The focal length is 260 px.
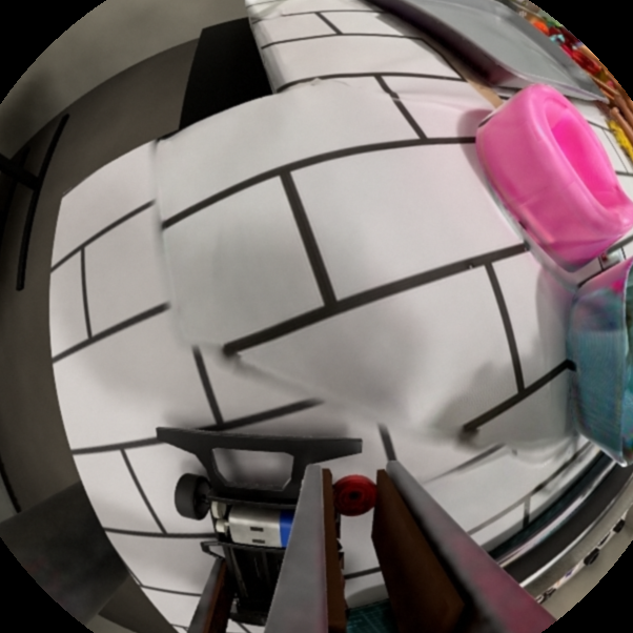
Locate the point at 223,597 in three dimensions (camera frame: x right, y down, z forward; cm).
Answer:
(-4.2, 12.5, 6.4)

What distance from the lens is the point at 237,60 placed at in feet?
1.658

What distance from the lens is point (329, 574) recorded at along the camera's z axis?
2.3cm

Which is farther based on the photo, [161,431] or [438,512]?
[161,431]

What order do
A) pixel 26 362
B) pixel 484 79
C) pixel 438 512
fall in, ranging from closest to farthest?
pixel 438 512 → pixel 484 79 → pixel 26 362

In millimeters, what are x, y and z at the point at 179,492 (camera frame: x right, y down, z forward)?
(-54, 69, 78)

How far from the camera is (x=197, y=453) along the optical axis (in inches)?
3.35

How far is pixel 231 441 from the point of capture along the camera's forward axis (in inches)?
3.37

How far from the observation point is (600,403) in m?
0.070

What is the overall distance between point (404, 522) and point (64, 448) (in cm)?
164.1

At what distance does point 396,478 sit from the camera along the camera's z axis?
5.1cm

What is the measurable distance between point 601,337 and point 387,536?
12.9 cm

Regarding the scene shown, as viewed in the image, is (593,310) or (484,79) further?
(484,79)

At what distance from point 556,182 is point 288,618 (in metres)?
0.150

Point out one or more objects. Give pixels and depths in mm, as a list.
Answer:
- grey tray (491,77): 111 mm
- pink toy potty (546,142): 65 mm
- black chassis (260,513): 80 mm

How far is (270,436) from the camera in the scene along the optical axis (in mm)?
87

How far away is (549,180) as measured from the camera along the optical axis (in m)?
0.072

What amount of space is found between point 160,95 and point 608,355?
190.4 centimetres
